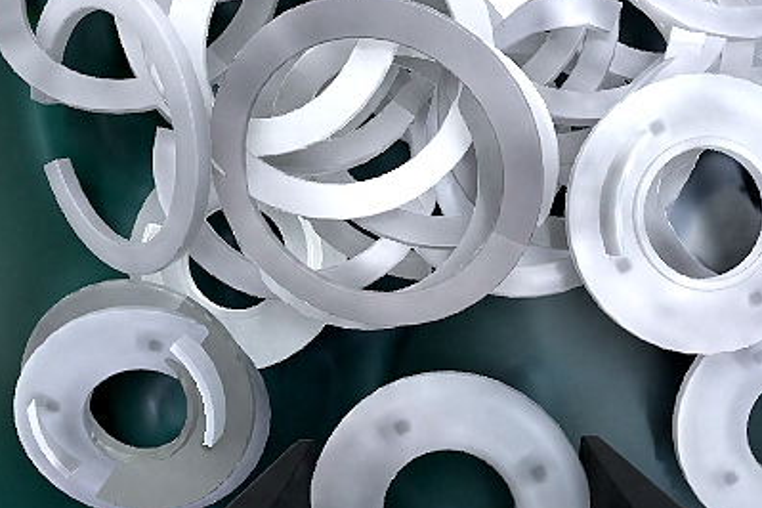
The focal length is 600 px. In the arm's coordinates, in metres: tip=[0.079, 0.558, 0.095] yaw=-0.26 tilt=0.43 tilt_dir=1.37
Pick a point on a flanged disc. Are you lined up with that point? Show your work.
Flanged disc: pixel (100, 333)
Where the gripper would land: (449, 437)
Error right in the image ~ -0.061 m
Error up in the image ~ 0.025 m
Image right, in the arm's axes = (cos(yaw), sin(yaw)) = (cos(-0.26), sin(-0.26)) = (0.966, -0.257)
Image up, in the arm's axes = (-sin(yaw), cos(yaw)) = (0.257, 0.966)
Move = error right * image right + error up * image up = -0.061 * (0.966, -0.257) + 0.025 * (0.257, 0.966) = (-0.053, 0.040) m
Goal = tip + move = (0.079, 0.558) + (-0.053, 0.040) = (0.026, 0.598) m
Distance to move = sqrt((-0.053)**2 + 0.040**2) = 0.066 m
Lined up (within 0.02 m)? 0.066 >= 0.02, so no
